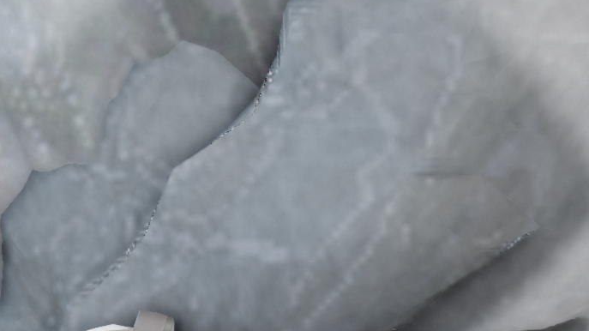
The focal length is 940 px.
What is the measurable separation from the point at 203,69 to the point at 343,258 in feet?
0.143

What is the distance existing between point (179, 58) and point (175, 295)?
1.61 inches

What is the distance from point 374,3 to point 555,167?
0.036 meters

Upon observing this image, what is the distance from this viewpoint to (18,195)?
0.632ft

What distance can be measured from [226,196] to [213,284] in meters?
0.015

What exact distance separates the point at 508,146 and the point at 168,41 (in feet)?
0.205

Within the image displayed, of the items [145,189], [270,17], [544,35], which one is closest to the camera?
[544,35]

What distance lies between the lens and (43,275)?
191mm

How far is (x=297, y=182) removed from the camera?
0.146 m

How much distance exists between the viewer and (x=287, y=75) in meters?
0.147

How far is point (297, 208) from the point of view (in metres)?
0.145

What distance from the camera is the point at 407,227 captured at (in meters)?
0.137

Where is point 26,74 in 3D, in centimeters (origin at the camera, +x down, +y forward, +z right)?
(-1.7, 17.8, -5.1)

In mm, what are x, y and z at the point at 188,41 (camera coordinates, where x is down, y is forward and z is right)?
(-21, 162, -18)

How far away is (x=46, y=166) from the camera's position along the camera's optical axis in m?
0.188

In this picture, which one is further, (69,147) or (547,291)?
(69,147)

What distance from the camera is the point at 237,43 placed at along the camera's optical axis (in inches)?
6.14

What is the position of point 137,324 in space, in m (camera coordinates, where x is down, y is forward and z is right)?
(0.027, 0.162, -0.027)

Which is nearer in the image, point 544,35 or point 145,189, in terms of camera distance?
point 544,35

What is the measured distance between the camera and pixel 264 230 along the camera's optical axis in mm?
149

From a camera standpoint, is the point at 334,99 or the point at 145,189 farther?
the point at 145,189

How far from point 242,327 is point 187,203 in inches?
0.89

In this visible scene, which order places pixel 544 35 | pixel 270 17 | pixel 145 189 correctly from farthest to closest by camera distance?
1. pixel 145 189
2. pixel 270 17
3. pixel 544 35
